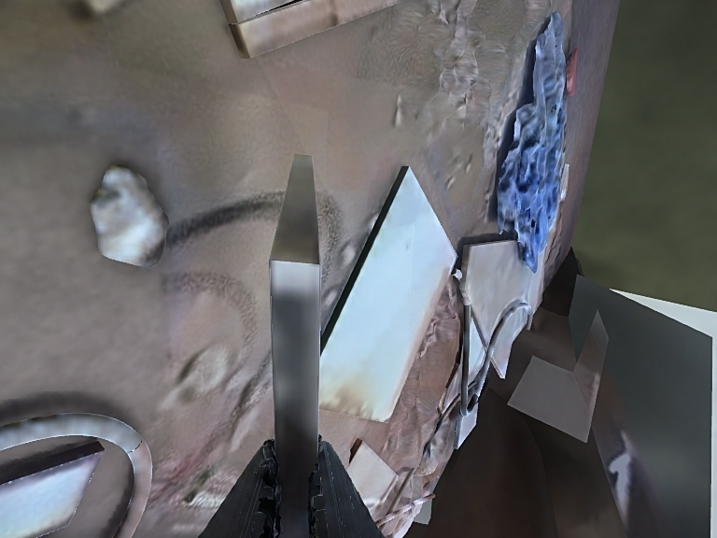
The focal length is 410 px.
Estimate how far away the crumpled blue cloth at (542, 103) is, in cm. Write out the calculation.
Real size ≈ 34.8 cm
Endpoints: (519, 247), (558, 12)
Apparent size = √((558 − 519)² + (247 − 12)²) = 238 px
Distance = focal length × real size ÷ apparent size = 410 × 34.8 ÷ 238 = 59.9 cm
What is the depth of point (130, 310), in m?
0.197
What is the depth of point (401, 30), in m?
0.305
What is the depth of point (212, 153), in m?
0.213
